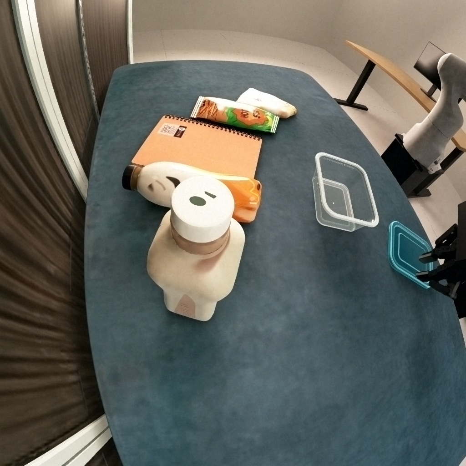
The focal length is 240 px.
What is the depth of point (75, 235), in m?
0.369
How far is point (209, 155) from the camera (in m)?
0.397
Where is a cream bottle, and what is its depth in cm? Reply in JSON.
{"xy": [216, 261], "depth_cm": 13.5}
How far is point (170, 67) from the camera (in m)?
0.579
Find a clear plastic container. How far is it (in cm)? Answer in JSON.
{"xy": [348, 207], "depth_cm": 41.9}
